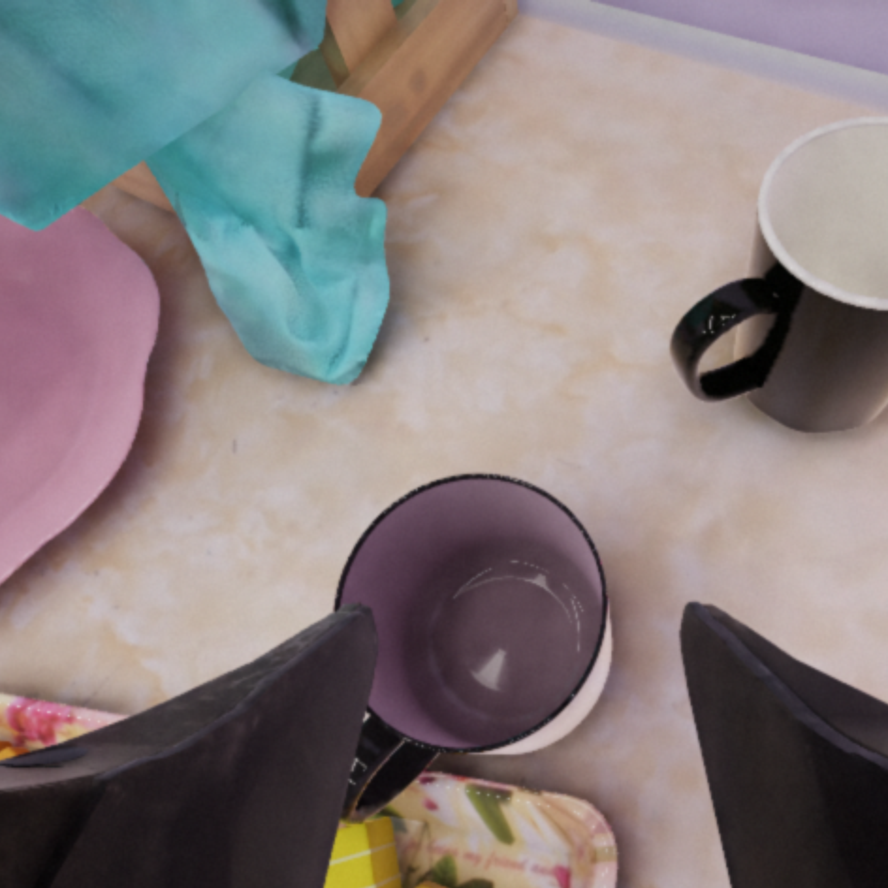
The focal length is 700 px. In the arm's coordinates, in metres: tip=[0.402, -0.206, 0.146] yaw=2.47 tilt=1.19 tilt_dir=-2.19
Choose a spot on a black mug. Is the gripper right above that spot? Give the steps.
Black mug: pixel (862, 277)
Where the gripper would land: (580, 682)
Error right in the picture ≈ 0.136 m
Error up in the picture ≈ 0.174 m
Picture right, in the arm's axes = (cos(yaw), sin(yaw)) = (cos(2.47), sin(2.47)) = (-0.783, 0.622)
Picture up, in the arm's axes = (-sin(yaw), cos(yaw)) = (-0.622, -0.783)
Move = error right * picture right + error up * picture up = 0.136 * (-0.783, 0.622) + 0.174 * (-0.622, -0.783) = (-0.215, -0.052) m
Target = tip + move = (0.402, -0.206) + (-0.215, -0.052) = (0.187, -0.258) m
Distance to move = sqrt((-0.215)^2 + (-0.052)^2) = 0.221 m
Lined up (within 0.02 m)? 0.221 >= 0.02, so no
